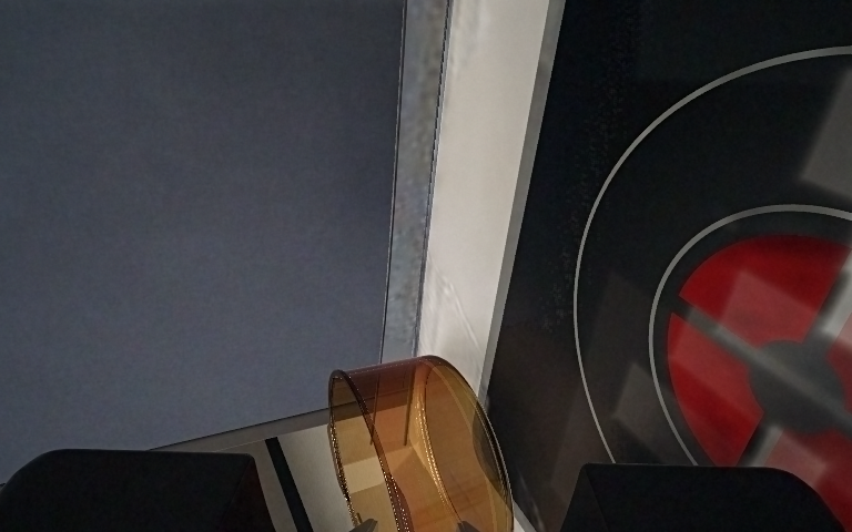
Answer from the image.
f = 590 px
What advance is still needed to bring the fingertips level with pixel (56, 401)?
Answer: 17.9 centimeters more.
The gripper must shift which way to line up with pixel (56, 401), left or right?
Answer: Left!
Along the approach vector, what's the offset from the TCP to pixel (636, 183)?
Answer: 1.0 centimeters in the pointing direction.
